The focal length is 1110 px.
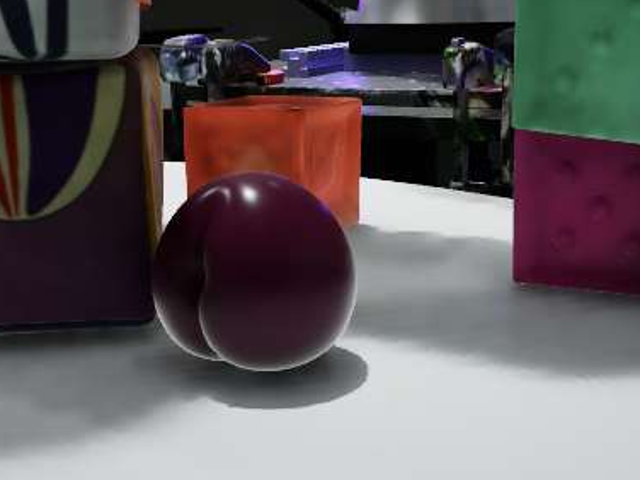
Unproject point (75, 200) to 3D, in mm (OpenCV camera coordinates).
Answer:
(-67, -11, 303)

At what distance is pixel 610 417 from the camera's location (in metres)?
0.26

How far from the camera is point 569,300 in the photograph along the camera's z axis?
1.144 ft

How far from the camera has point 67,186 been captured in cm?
30.2

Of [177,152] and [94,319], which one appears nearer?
[94,319]

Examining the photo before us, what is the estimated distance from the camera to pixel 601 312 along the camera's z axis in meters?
0.34

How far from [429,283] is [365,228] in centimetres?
9.0

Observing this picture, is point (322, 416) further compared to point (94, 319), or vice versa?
point (94, 319)

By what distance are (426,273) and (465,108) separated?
0.34m

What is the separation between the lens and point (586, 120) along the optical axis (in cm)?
33.2

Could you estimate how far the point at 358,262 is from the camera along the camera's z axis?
401 mm

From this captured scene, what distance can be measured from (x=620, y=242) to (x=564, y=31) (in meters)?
0.07

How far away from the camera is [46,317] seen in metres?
0.31

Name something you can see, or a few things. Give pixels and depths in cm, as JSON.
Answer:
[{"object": "green block", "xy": [586, 75], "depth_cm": 33.1}, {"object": "dark red toy plum", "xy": [252, 240], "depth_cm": 26.7}]

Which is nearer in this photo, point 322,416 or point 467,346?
point 322,416

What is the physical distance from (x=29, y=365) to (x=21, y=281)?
0.079ft

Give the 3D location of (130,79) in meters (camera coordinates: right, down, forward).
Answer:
(-0.052, -0.044, 0.303)

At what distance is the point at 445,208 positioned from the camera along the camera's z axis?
49.7 centimetres
